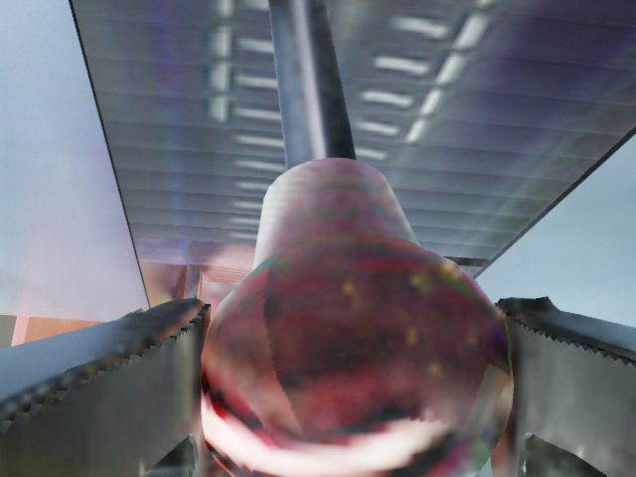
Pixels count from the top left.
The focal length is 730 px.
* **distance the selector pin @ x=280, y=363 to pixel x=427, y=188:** 29.9 cm
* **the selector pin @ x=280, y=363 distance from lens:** 5.4 cm
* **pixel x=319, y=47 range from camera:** 9.1 cm
